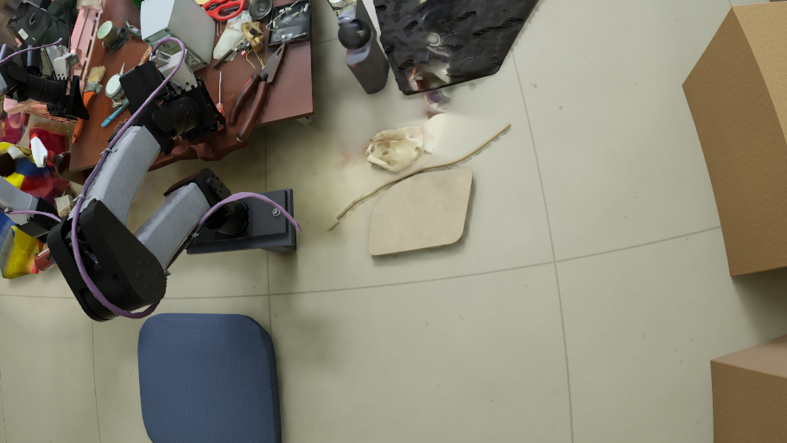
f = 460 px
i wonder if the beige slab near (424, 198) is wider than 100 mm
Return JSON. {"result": true}
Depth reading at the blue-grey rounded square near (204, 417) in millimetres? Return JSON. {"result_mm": 851}
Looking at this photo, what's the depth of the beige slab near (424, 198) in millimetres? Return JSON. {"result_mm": 900}
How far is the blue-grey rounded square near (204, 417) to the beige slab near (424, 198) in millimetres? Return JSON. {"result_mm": 684}
